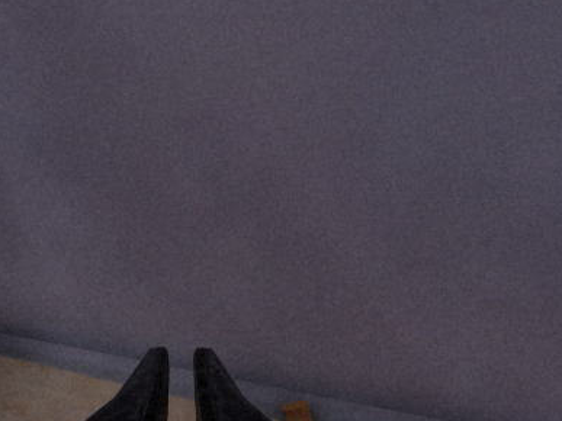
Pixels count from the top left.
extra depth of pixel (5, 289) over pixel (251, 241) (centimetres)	14.7
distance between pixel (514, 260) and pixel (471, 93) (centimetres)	13.5
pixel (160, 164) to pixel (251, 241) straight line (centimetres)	10.2
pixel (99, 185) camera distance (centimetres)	43.7
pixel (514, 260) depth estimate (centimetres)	39.7
